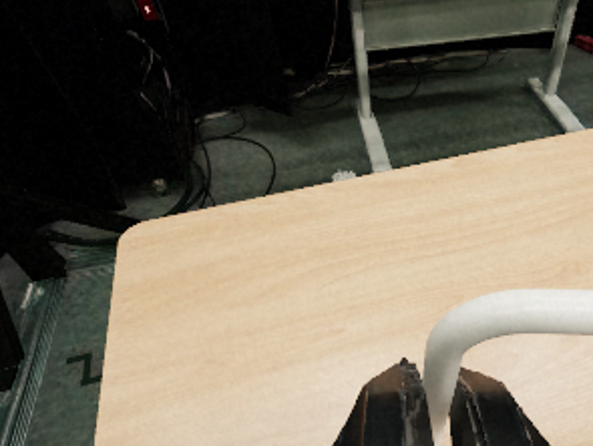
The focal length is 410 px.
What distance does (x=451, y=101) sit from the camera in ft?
5.81

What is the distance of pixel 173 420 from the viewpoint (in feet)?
0.93

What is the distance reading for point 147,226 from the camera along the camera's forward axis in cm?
44.2

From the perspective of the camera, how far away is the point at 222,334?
328mm

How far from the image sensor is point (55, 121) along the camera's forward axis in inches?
54.67

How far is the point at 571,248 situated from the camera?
31.4cm

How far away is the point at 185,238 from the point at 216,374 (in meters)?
0.15

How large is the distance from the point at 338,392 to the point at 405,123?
1573 mm

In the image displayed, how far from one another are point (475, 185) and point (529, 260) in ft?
0.35

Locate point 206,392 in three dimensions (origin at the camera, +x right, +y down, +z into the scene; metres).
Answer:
(-0.061, 0.121, 0.293)

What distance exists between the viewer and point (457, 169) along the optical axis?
0.42m

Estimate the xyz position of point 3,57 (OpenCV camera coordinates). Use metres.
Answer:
(-0.642, -0.342, 1.292)

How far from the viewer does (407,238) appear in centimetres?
36.3

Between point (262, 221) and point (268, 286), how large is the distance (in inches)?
3.14

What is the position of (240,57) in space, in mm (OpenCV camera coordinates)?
(-163, -574, 1847)

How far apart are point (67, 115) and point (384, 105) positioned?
3.516 ft

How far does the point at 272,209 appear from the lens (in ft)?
1.40

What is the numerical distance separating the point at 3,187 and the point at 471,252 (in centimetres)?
119.5
